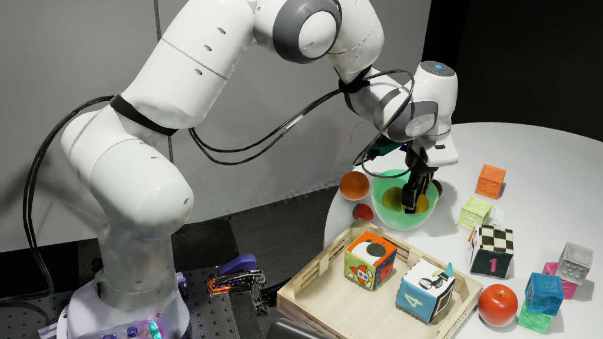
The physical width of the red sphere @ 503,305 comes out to 0.07 m.
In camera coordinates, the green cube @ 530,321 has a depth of 1.34 m.
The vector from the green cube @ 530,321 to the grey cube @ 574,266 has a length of 0.14 m.
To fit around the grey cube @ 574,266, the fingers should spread 0.07 m.
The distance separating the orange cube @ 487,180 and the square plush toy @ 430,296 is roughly 0.44 m.
